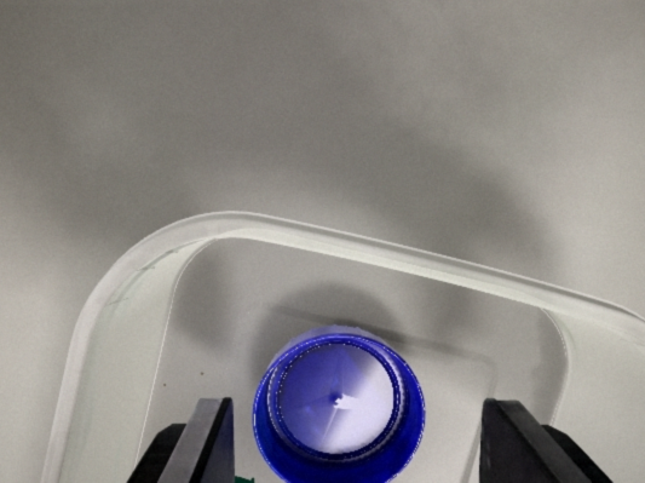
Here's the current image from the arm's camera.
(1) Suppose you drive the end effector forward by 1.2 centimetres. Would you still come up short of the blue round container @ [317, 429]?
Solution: Yes.
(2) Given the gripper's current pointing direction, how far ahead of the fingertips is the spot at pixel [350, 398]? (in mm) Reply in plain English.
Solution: Along where the gripper points, the separation between its tips and the spot at pixel [350, 398] is 25 millimetres.
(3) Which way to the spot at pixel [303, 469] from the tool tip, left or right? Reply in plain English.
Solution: The side of the gripper that the spot at pixel [303, 469] is on is the left.
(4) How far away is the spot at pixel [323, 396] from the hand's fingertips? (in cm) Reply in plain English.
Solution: The separation between the fingertips and the spot at pixel [323, 396] measures 2.5 centimetres.
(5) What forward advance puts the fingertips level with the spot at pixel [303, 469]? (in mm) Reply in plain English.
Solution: To be level with the spot at pixel [303, 469], the gripper must still advance 20 millimetres.
